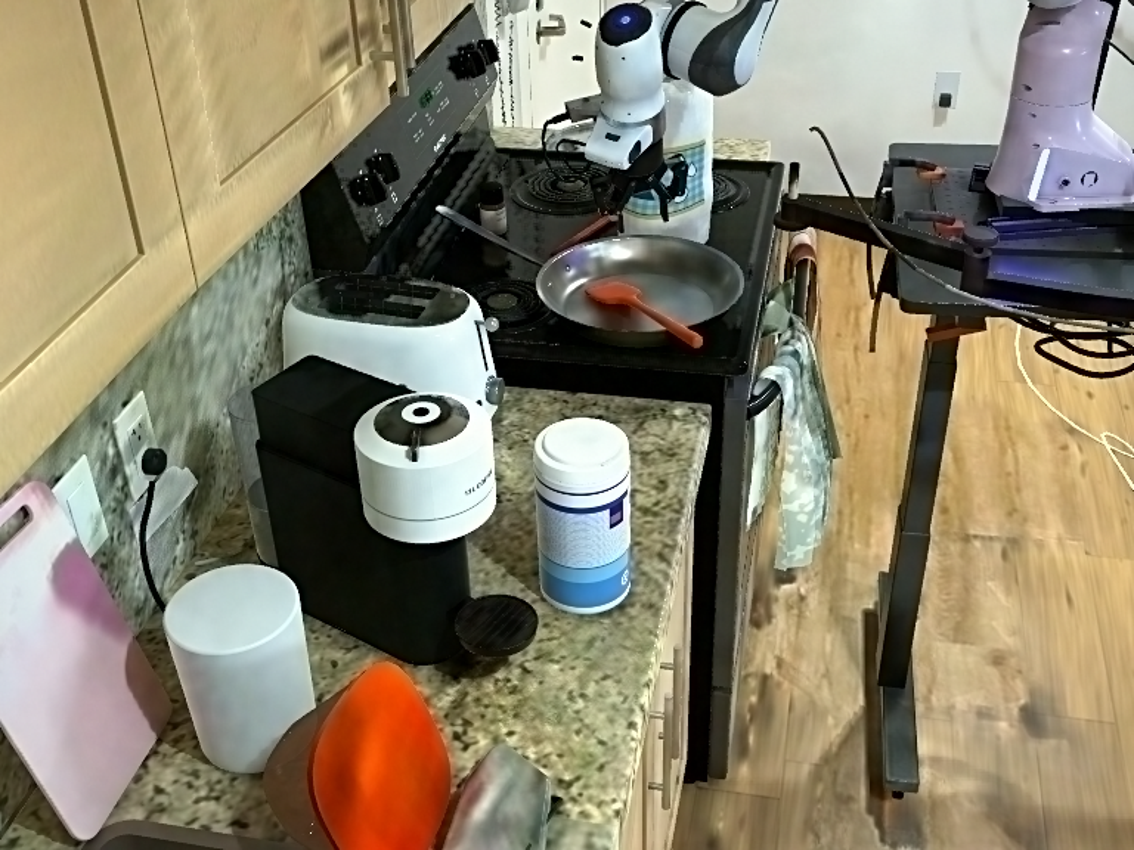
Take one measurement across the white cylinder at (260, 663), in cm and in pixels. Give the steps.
Real size ≈ 12.5 cm
Edge pixels: (182, 687), (307, 649)
Apparent size = √((307 − 182)² + (687 − 649)²) = 131 px
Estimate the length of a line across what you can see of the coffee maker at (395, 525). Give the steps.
Real size ≈ 31.5 cm
Edge pixels: (390, 382), (400, 661)
Apparent size = √((400 − 390)² + (661 − 382)²) = 279 px
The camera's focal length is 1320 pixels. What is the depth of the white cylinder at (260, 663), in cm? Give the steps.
Depth = focal length × real size ÷ apparent size = 1320 × 12.5 ÷ 131 = 126.0 cm
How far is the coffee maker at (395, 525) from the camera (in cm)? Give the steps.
Depth = focal length × real size ÷ apparent size = 1320 × 31.5 ÷ 279 = 149.0 cm
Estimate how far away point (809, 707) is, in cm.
255.3
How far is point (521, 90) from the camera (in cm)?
313.6
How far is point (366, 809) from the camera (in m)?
1.194
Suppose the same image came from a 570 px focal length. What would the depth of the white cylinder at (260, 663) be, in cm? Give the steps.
Depth = focal length × real size ÷ apparent size = 570 × 12.5 ÷ 131 = 54.4 cm
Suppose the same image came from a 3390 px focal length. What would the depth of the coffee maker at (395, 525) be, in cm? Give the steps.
Depth = focal length × real size ÷ apparent size = 3390 × 31.5 ÷ 279 = 382.7 cm
